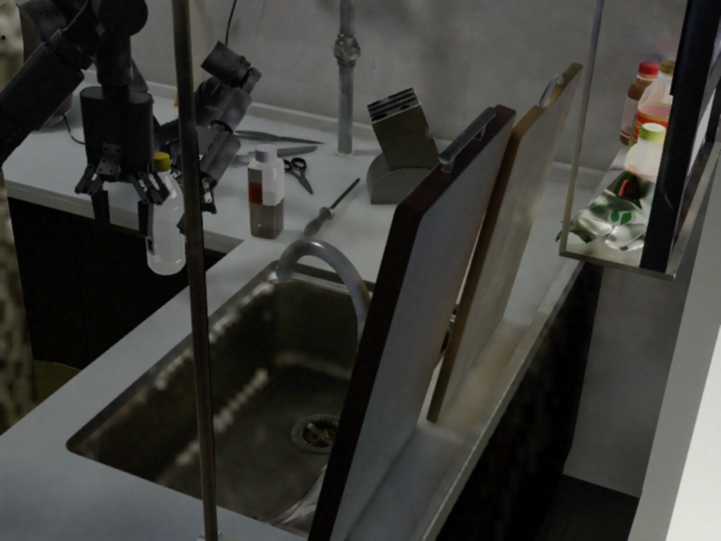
Depth to the white-capped bottle near column 262, row 214, please. Report lengths in feet.
Answer:
Approx. 6.0 feet
Is the dark chopping board near column 407, row 323 or is the spot at pixel column 86, row 134 the farther one from the camera?
Answer:
The spot at pixel column 86, row 134
Report the depth value at the light wooden chopping board near column 508, row 215. Report lengths in feet.
Answer:
Approx. 4.2 feet
Which one is less deep in the scene, the grey steel pipe near column 347, row 61 or the chrome tap spout near column 347, row 276?
Answer:
The chrome tap spout
Check whether the distance from the camera to the spot at pixel column 185, row 53 is below 6.8 feet.
Answer:
Yes
